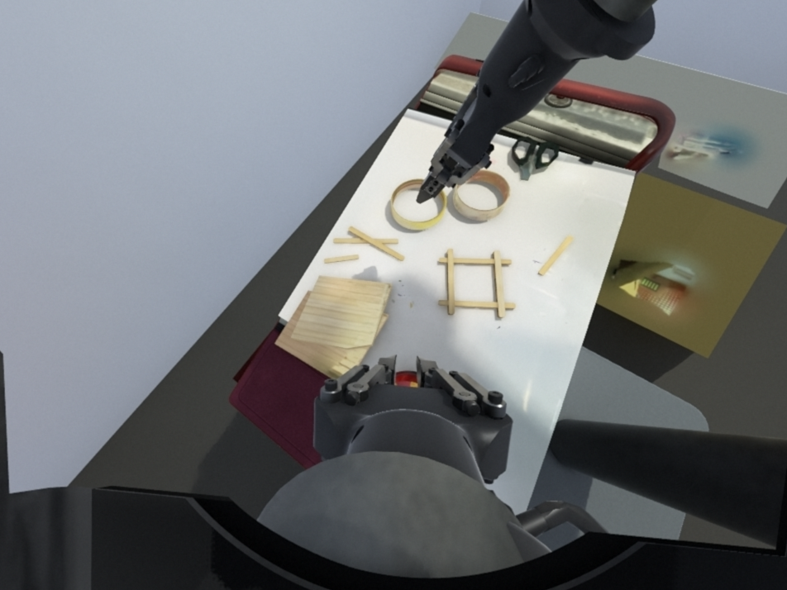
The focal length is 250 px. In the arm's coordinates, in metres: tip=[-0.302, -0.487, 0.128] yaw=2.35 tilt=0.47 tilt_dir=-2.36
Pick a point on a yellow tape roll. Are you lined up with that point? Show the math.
Yellow tape roll: at (412, 182)
Spot straight below the gripper: (404, 372)
Error right in the image ≈ 0.001 m
Error up in the image ≈ 0.335 m
Image right, in the arm's axes = (cos(yaw), sin(yaw)) = (cos(2.35), sin(2.35)) = (-0.703, 0.711)
Image up, in the arm's axes = (-sin(yaw), cos(yaw)) = (-0.711, -0.703)
Move = error right × image right + error up × image up = 0.001 × (-0.703, 0.711) + 0.335 × (-0.711, -0.703) = (-0.239, -0.235) m
Target = tip + move = (-0.302, -0.487) + (-0.239, -0.235) = (-0.541, -0.722) m
Length of the move = √((-0.239)² + (-0.235)²) = 0.335 m
Lined up (within 0.02 m)? 0.335 ≥ 0.02, so no
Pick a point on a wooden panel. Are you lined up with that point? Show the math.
Wooden panel: at (331, 304)
Spot straight below the gripper: (404, 372)
Error right in the image ≈ -0.112 m
Error up in the image ≈ 0.094 m
Image right, in the arm's axes = (cos(yaw), sin(yaw)) = (cos(2.35), sin(2.35)) = (-0.703, 0.711)
Image up, in the arm's axes = (-sin(yaw), cos(yaw)) = (-0.711, -0.703)
Move = error right × image right + error up × image up = -0.112 × (-0.703, 0.711) + 0.094 × (-0.711, -0.703) = (0.012, -0.146) m
Target = tip + move = (-0.302, -0.487) + (0.012, -0.146) = (-0.290, -0.633) m
Length of the move = √(0.012² + (-0.146)²) = 0.146 m
Lined up (within 0.02 m)? 0.146 ≥ 0.02, so no
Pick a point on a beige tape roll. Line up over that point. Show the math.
Beige tape roll: at (485, 174)
Spot straight below the gripper: (404, 372)
Error right in the image ≈ 0.129 m
Error up in the image ≈ 0.352 m
Image right, in the arm's axes = (cos(yaw), sin(yaw)) = (cos(2.35), sin(2.35)) = (-0.703, 0.711)
Image up, in the arm's axes = (-sin(yaw), cos(yaw)) = (-0.711, -0.703)
Move = error right × image right + error up × image up = 0.129 × (-0.703, 0.711) + 0.352 × (-0.711, -0.703) = (-0.341, -0.156) m
Target = tip + move = (-0.302, -0.487) + (-0.341, -0.156) = (-0.643, -0.643) m
Length of the move = √((-0.341)² + (-0.156)²) = 0.375 m
Already lined up (within 0.02 m)? 0.375 ≥ 0.02, so no
